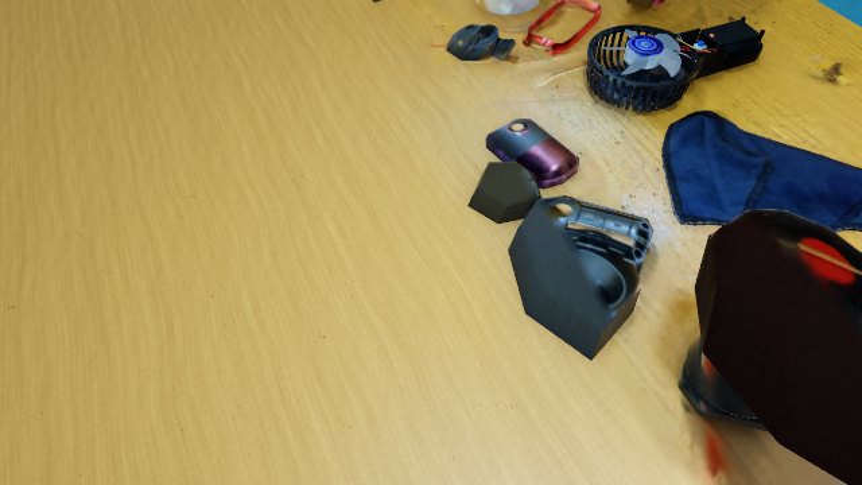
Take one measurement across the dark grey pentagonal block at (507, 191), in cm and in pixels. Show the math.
True size ≈ 4.0 cm
Opposite edges: (491, 219), (522, 167)
Size in the image = √((522 - 491)² + (219 - 167)²) = 61 px
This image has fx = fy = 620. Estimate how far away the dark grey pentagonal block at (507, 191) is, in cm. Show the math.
Depth = focal length · true size / size in the image = 620 · 4.0 / 61 = 40.7 cm
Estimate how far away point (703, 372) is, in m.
0.291
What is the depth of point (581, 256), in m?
0.340
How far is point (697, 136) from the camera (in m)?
0.410
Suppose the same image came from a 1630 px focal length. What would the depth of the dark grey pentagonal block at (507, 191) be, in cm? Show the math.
Depth = focal length · true size / size in the image = 1630 · 4.0 / 61 = 106.9 cm
